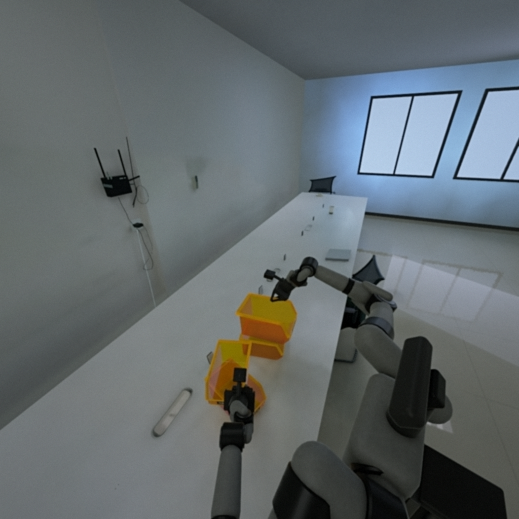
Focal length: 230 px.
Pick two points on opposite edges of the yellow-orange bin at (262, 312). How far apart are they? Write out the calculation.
Real span ≈ 25.0 cm
Edge pixels: (237, 310), (294, 324)
Span in pixels = sqrt((294 - 237)^2 + (324 - 310)^2) = 59 px
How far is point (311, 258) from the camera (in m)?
0.900
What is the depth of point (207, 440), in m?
0.919
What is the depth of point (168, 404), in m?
1.042
